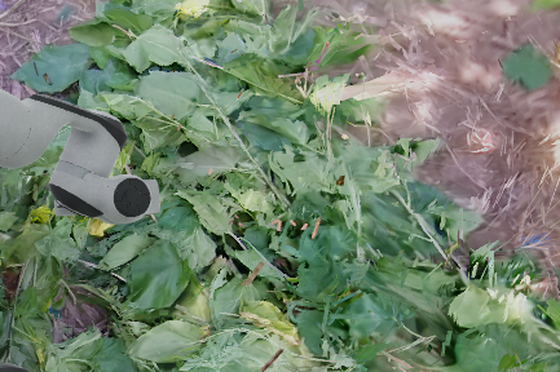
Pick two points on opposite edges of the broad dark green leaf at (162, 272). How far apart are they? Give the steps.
Physical span ≈ 12.7 cm
Edge pixels: (133, 302), (181, 254)
Span in the image = √((181 - 133)² + (302 - 254)²) = 68 px
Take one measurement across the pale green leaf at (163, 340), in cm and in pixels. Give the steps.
Physical span ≈ 13.2 cm
Edge pixels: (133, 343), (205, 336)
Span in the image = √((205 - 133)² + (343 - 336)²) = 72 px
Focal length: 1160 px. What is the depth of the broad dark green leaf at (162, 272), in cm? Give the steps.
Distance from the camera = focal length · physical span / span in the image = 1160 · 12.7 / 68 = 216.6 cm
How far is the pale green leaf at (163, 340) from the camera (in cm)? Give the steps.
Distance from the camera = focal length · physical span / span in the image = 1160 · 13.2 / 72 = 212.7 cm
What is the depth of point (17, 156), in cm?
183.0
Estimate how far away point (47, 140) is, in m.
1.880
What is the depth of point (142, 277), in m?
2.198
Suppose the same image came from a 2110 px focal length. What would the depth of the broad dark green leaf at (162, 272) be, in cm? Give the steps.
Distance from the camera = focal length · physical span / span in the image = 2110 · 12.7 / 68 = 394.1 cm
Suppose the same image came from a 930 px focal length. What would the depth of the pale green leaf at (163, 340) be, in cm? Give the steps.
Distance from the camera = focal length · physical span / span in the image = 930 · 13.2 / 72 = 170.5 cm
